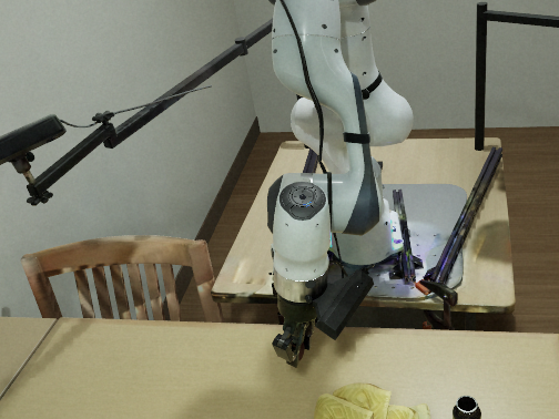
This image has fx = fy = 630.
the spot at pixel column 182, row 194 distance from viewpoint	2.77 m
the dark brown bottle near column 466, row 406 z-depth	1.06 m
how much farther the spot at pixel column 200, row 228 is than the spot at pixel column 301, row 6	2.00 m
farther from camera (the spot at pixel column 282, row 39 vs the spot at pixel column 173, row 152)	The spot at pixel column 173, row 152
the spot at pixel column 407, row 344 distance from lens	1.27 m
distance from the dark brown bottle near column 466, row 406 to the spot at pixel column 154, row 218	1.68 m
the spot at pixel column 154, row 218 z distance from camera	2.50 m
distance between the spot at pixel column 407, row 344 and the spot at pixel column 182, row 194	1.68 m
